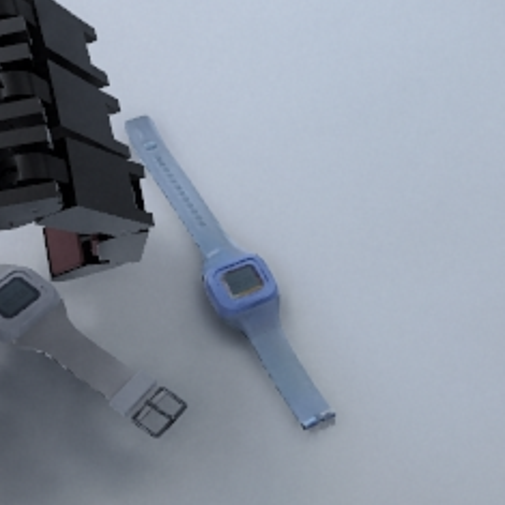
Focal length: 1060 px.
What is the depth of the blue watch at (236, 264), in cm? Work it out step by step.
Actual span ≈ 3.2 cm
Edges: (204, 281), (257, 254)
Span in pixels = √((257 − 204)² + (281 − 254)²) = 59 px
Distance from the camera = focal length × actual span / span in pixels = 1060 × 3.2 / 59 = 57.5 cm
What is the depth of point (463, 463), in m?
0.513
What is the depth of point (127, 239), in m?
0.467
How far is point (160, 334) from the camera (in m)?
0.535
